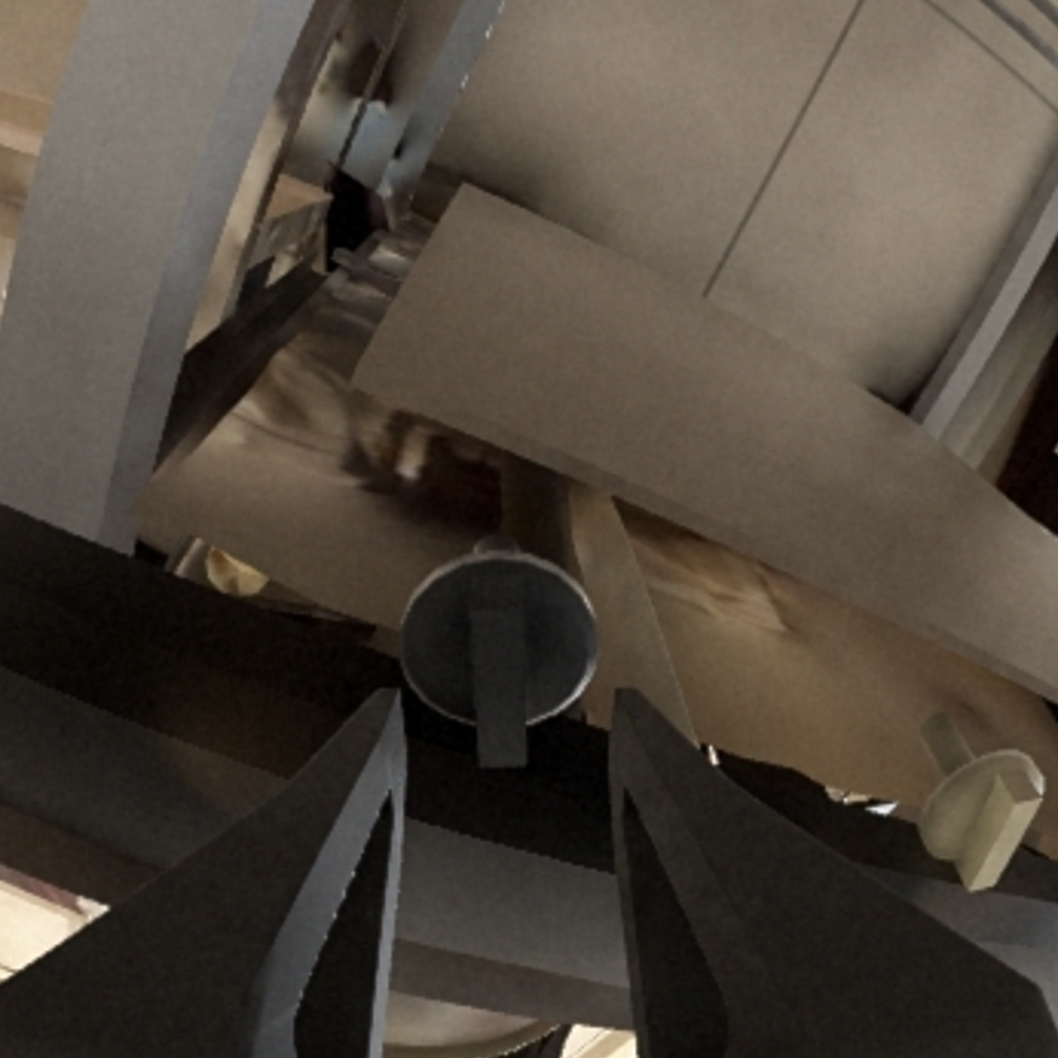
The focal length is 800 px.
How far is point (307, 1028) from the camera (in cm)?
8.5
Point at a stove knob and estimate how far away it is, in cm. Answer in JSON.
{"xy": [503, 643], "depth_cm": 11.9}
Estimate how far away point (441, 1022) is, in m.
0.31
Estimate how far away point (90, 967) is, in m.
0.05
